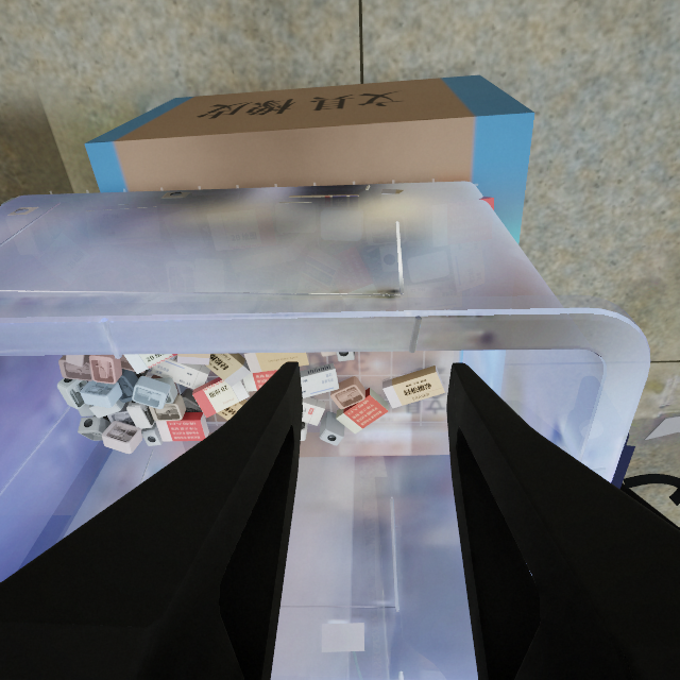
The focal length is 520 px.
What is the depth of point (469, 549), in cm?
10.0
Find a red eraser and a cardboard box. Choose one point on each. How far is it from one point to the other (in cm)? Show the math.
Red eraser: pixel (177, 430), depth ≈ 49.7 cm
Cardboard box: pixel (322, 104), depth ≈ 44.8 cm
Gap across the image ≈ 32.2 cm
Depth gap = 49.7 − 44.8 = 4.9 cm
Distance = √(gap across the image² + depth gap²) = √(32.2² + 4.9²) = 32.6 cm
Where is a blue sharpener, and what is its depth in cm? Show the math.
Pixel: (142, 393)
Opposite edges: (133, 386), (167, 398)
Size in the image = √((167 − 133)² + (398 − 386)²) = 36 px
Real size ≈ 3.0 cm
Distance = focal length × real size / size in the image = 520 × 3.0 / 36 = 43.3 cm
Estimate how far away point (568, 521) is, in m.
0.06
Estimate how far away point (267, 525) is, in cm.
10.2
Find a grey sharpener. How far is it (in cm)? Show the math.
Pixel: (330, 427)
Opposite edges: (320, 422), (344, 434)
Size in the image = √((344 − 320)² + (434 − 422)²) = 27 px
Real size ≈ 2.6 cm
Distance = focal length × real size / size in the image = 520 × 2.6 / 27 = 50.1 cm
